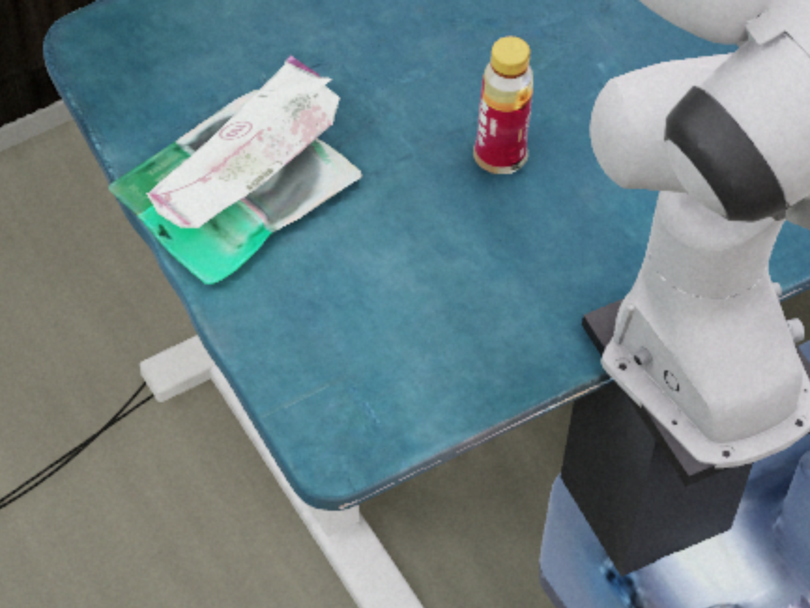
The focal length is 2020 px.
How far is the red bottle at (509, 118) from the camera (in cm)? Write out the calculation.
Real size: about 5.1 cm
Opposite edges: (479, 116), (528, 120)
Size in pixels = sqrt((528 - 479)^2 + (120 - 116)^2) = 49 px
Distance = focal length * real size / size in pixels = 2020 * 5.1 / 49 = 210.2 cm
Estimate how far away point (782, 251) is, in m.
2.06
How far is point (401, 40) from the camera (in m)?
2.24
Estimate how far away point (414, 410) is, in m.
1.98
